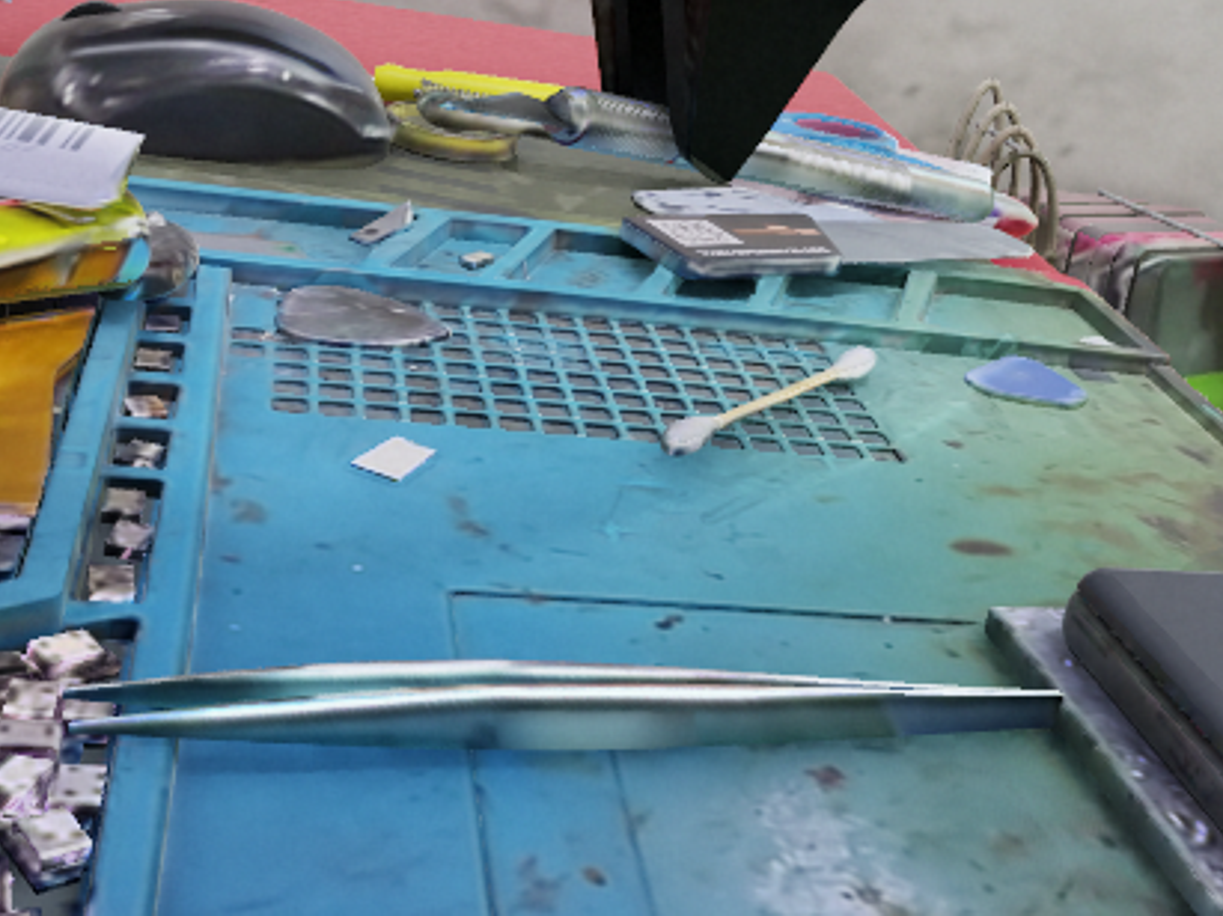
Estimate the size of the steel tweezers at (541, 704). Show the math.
True span ≈ 12.5 cm
Opposite edges: (113, 704), (1061, 704)
Span in pixels = 1061 − 113 = 948 px
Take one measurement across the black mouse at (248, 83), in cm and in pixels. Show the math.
True span ≈ 8.9 cm
Opposite edges: (9, 59), (380, 97)
Span in pixels = √((380 − 9)² + (97 − 59)²) = 373 px
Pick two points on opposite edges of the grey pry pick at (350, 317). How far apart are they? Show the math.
True span ≈ 3.3 cm
Opposite edges: (276, 311), (448, 326)
Span in pixels = √((448 − 276)² + (326 − 311)²) = 173 px
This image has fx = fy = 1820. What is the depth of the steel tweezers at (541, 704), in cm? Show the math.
Depth = focal length × true span ÷ span in pixels = 1820 × 12.5 ÷ 948 = 24.0 cm
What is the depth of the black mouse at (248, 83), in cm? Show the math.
Depth = focal length × true span ÷ span in pixels = 1820 × 8.9 ÷ 373 = 43.4 cm
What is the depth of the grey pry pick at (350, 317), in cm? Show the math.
Depth = focal length × true span ÷ span in pixels = 1820 × 3.3 ÷ 173 = 34.7 cm
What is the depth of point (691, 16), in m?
0.236
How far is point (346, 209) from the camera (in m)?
0.411
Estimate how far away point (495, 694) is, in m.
0.222
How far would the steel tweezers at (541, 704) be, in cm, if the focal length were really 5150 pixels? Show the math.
Depth = focal length × true span ÷ span in pixels = 5150 × 12.5 ÷ 948 = 67.9 cm
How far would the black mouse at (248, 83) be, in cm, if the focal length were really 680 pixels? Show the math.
Depth = focal length × true span ÷ span in pixels = 680 × 8.9 ÷ 373 = 16.2 cm
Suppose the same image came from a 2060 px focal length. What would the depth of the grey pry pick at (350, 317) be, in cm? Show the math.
Depth = focal length × true span ÷ span in pixels = 2060 × 3.3 ÷ 173 = 39.3 cm
